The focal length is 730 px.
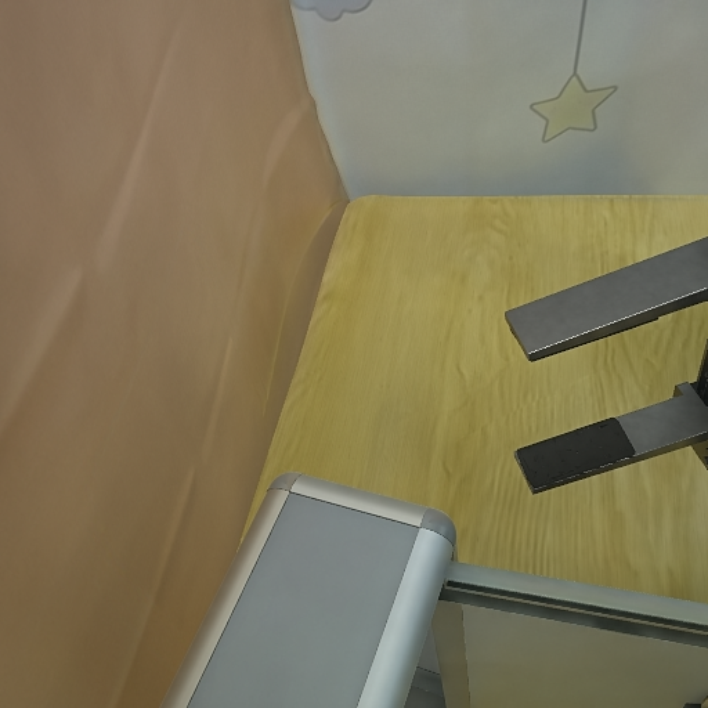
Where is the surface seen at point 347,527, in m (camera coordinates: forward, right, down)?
(0.345, -0.003, 0.082)

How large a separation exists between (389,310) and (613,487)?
0.307m

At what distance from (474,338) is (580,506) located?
0.216 meters

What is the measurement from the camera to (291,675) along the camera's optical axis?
12.04 inches

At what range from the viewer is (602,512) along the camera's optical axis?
24.93 inches

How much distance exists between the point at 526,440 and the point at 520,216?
12.67 inches

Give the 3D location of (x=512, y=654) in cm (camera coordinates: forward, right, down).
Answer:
(40.5, 8.7, 16.6)

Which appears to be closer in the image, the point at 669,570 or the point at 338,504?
the point at 338,504

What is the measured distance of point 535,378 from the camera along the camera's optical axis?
73.4cm

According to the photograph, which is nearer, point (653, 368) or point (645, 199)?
point (653, 368)

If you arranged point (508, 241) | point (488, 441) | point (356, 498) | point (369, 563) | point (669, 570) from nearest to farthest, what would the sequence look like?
point (369, 563)
point (356, 498)
point (669, 570)
point (488, 441)
point (508, 241)

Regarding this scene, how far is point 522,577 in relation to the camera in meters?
0.334

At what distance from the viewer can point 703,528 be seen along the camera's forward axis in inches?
24.06

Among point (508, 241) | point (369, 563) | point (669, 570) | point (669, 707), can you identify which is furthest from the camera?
point (508, 241)

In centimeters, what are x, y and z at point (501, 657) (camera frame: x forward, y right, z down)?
(41.3, 8.3, 17.1)

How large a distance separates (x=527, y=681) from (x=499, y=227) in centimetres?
57.1

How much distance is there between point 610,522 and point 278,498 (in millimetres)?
377

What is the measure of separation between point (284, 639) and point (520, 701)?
22.9 centimetres

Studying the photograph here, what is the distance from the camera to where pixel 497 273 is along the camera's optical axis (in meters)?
0.835

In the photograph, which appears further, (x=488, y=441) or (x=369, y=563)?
(x=488, y=441)

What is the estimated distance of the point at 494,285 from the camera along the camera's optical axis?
2.701ft

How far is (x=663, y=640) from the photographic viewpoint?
1.119 feet

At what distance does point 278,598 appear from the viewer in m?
0.328
